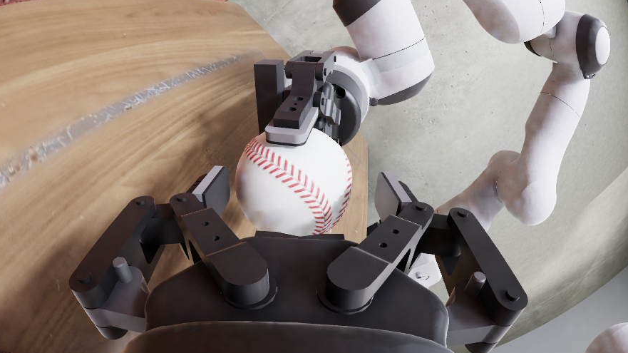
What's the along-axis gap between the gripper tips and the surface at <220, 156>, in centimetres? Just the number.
20.0
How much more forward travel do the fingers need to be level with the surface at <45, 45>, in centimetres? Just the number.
9.1
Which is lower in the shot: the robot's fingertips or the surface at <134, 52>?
The robot's fingertips
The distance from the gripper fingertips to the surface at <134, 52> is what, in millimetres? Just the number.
362
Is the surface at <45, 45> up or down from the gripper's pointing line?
up
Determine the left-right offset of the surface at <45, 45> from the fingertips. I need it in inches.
left by 13.0
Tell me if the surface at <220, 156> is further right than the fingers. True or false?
False
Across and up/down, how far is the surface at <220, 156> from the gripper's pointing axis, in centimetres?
left by 12.1; down by 5.8
